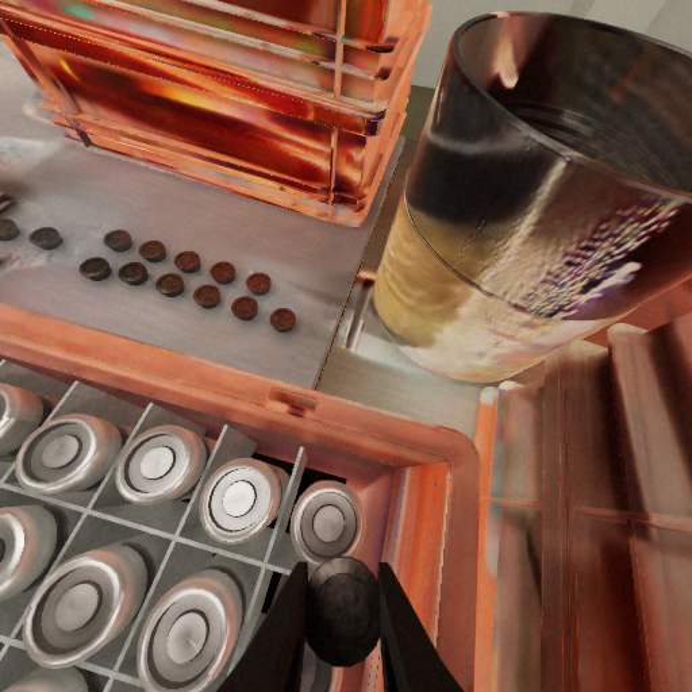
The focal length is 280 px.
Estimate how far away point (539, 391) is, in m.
0.192
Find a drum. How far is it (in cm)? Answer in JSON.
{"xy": [471, 275], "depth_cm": 15.8}
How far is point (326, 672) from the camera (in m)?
0.099
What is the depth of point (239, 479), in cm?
12.3
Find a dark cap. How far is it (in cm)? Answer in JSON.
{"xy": [350, 588], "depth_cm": 8.1}
